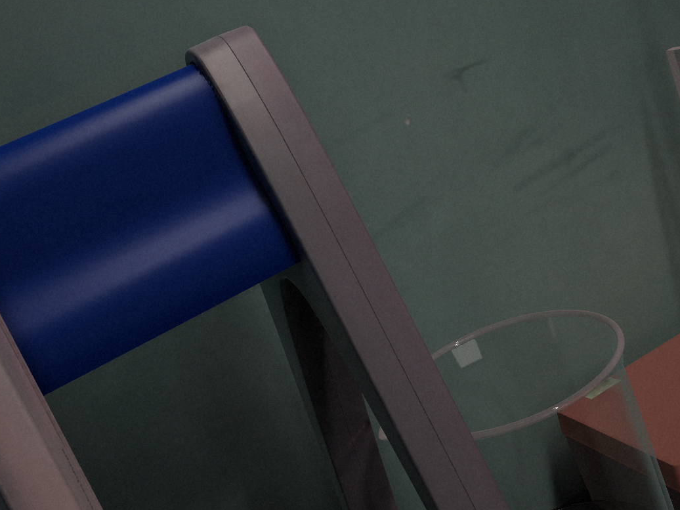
Q: How far off is the surface at (421,472) from whoever took this picture, in centimetres?
A: 28.0
Q: If I'm looking through this camera, how far away is the surface at (644,11), in centimetres?
A: 46.1
Q: For this photo, is the surface at (251,130) or the surface at (417,130) closer to the camera?
A: surface at (251,130)
Q: I need to know: is the surface at (382,447) nearer the camera than the surface at (386,285) is? (Y/N)
A: N
Q: Say the depth of the surface at (617,219). Give it in centimetres.
A: 46.9
Q: dist the surface at (417,130) to the surface at (644,11), in centimetres?
A: 14.0
